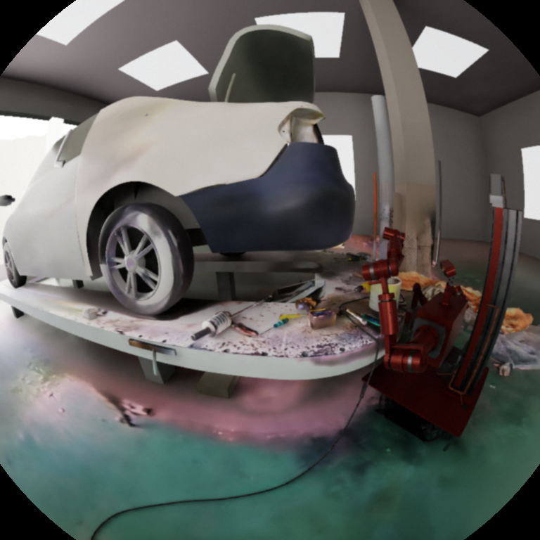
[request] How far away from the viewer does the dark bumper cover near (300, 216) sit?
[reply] 0.852m
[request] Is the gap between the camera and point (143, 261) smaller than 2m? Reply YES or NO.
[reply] YES
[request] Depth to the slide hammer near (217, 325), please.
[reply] 0.916m
